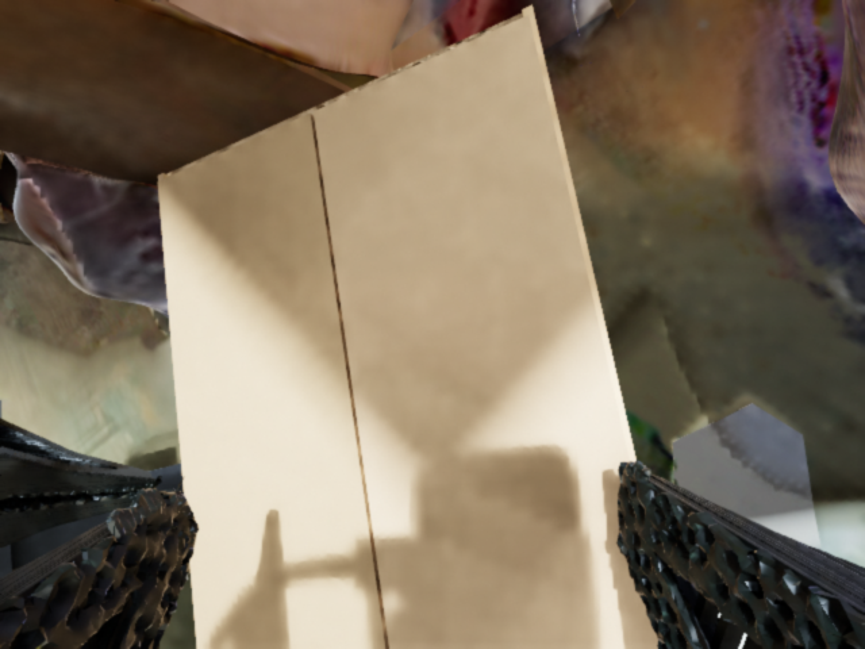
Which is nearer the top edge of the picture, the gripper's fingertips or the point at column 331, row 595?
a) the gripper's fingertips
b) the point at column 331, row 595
a
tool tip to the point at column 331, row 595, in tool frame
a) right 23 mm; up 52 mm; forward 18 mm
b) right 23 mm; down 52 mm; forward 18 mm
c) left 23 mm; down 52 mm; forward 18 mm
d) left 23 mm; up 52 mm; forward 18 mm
c
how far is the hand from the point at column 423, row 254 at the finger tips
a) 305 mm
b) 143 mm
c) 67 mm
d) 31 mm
c
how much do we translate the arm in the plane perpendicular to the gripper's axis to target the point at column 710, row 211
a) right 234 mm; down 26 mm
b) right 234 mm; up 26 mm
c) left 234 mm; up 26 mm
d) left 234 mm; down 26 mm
b
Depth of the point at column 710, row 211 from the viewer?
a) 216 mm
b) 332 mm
b
